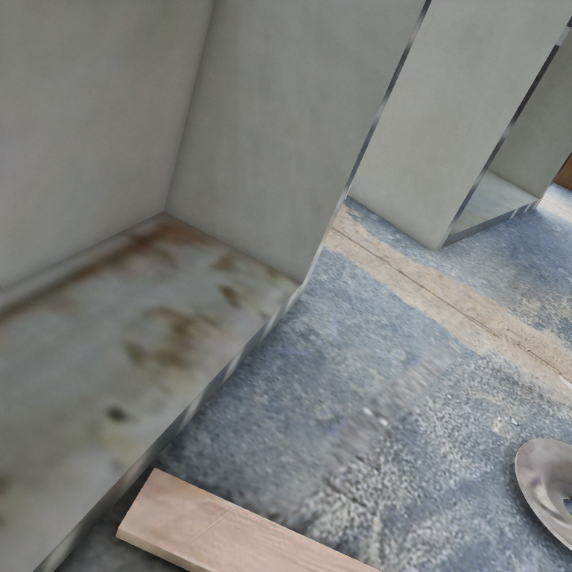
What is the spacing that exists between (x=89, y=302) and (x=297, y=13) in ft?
0.788

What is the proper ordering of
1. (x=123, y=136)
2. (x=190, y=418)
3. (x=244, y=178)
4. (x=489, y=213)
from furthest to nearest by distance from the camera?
(x=489, y=213) > (x=244, y=178) > (x=123, y=136) > (x=190, y=418)

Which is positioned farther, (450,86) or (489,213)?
(489,213)

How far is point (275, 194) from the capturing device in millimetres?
420

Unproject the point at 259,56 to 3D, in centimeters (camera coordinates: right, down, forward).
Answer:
(-1.9, -16.7, 38.2)

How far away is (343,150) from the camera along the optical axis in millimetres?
384

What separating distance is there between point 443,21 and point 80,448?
1.832ft

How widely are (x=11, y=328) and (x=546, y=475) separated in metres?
0.366

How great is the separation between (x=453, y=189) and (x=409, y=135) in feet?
0.280

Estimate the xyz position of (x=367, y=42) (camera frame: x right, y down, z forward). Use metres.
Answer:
(0.054, -0.162, 0.349)

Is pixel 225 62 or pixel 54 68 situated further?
pixel 225 62

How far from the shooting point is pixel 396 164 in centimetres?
65.2

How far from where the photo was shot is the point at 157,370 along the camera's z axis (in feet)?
1.026

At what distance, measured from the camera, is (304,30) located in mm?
362

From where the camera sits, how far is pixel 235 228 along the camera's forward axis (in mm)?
447

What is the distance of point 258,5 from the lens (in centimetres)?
36.8

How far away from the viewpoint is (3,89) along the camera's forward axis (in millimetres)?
257

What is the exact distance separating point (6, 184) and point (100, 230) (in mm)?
107

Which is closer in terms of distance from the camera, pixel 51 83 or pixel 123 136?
pixel 51 83

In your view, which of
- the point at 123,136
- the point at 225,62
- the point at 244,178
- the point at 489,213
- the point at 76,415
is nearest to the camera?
the point at 76,415

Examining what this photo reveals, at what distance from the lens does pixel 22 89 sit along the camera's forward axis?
0.267 m

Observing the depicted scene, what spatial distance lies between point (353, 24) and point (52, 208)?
0.753 ft

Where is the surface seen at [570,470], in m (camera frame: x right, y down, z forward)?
(0.207, 0.134, 0.382)
